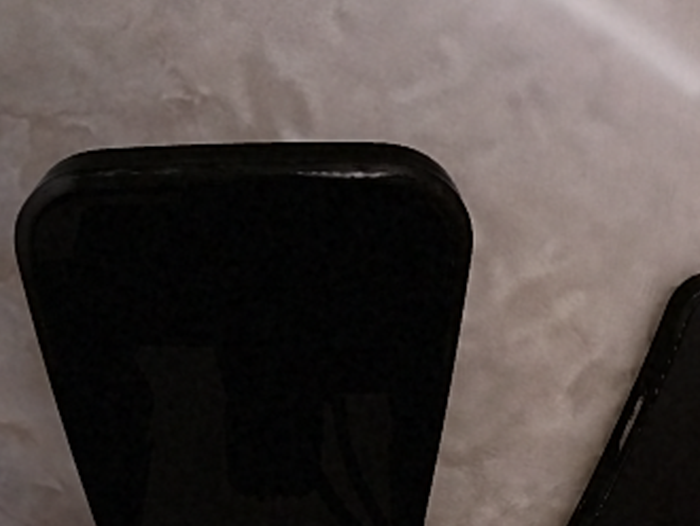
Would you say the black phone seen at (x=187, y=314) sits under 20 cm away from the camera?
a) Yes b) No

a

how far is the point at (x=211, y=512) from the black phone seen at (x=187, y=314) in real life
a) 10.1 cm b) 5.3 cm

b

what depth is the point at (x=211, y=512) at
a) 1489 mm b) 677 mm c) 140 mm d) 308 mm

c

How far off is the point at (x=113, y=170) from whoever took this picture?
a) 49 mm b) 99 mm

b

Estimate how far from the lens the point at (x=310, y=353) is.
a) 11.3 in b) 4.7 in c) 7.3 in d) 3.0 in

b

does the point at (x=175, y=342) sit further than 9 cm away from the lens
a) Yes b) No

a

